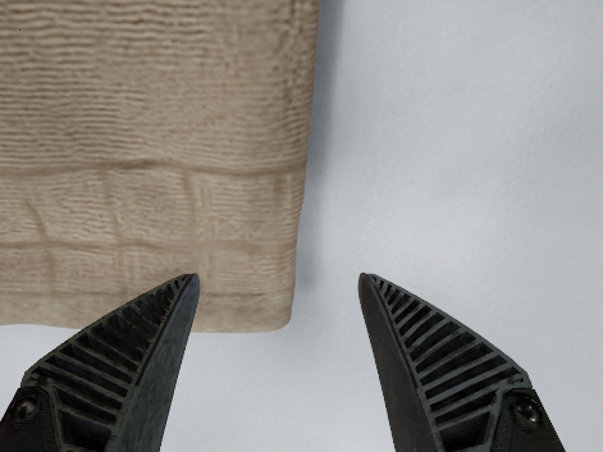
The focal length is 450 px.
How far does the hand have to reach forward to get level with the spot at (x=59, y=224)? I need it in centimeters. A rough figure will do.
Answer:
2
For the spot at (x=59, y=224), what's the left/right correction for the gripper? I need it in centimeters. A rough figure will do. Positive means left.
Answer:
8
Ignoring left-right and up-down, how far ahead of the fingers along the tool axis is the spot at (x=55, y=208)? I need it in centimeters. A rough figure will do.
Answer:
2
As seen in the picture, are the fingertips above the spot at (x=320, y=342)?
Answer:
yes
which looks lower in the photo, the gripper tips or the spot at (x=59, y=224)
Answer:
the gripper tips
